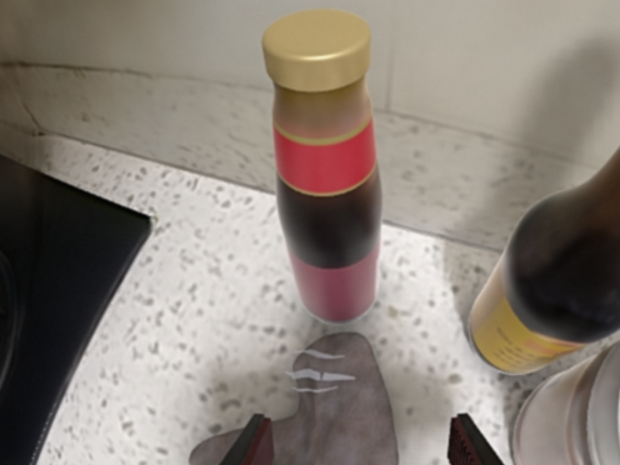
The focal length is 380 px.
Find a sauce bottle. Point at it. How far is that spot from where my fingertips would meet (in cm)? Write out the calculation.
Where the fingertips would meet: pixel (360, 431), depth ≈ 14.9 cm
Sauce bottle: pixel (336, 198), depth ≈ 14.1 cm
Ahead = object depth - fingertip depth = 14.1 - 14.9 = -0.8 cm
Right of the fingertips ≈ -0.9 cm
Down from the fingertips ≈ -10.2 cm
Total distance = √(ahead² + right² + down²) = √((-0.8)² + (-0.9)² + (-10.2)²) = 10.3 cm
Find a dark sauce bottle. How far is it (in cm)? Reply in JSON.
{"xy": [605, 254], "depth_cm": 11.9}
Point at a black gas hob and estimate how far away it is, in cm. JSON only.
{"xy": [64, 299], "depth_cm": 23.8}
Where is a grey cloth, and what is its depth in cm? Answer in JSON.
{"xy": [344, 444], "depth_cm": 17.9}
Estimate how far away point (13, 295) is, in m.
0.228
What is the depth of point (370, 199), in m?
0.153
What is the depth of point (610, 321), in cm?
12.9
